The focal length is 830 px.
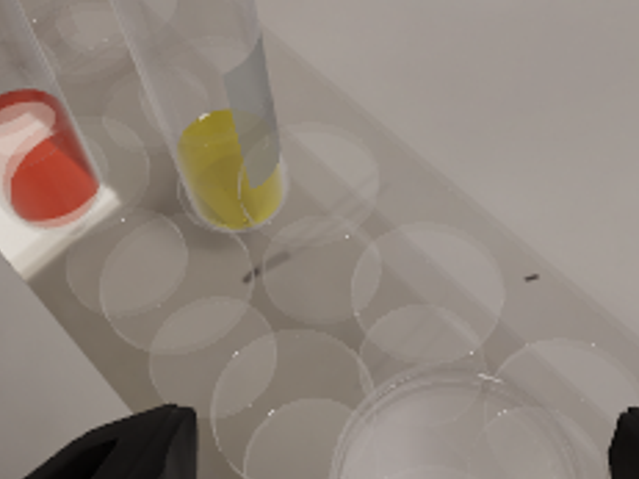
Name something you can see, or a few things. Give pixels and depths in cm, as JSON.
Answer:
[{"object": "test tube", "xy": [471, 458], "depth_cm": 13.2}]

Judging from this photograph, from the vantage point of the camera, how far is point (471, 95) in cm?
28.1

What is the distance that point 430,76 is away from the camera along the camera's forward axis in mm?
287

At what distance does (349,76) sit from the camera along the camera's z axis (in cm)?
29.0

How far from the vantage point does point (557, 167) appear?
264 mm

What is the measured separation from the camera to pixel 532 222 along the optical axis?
10.00 inches

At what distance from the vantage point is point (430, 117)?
278 millimetres
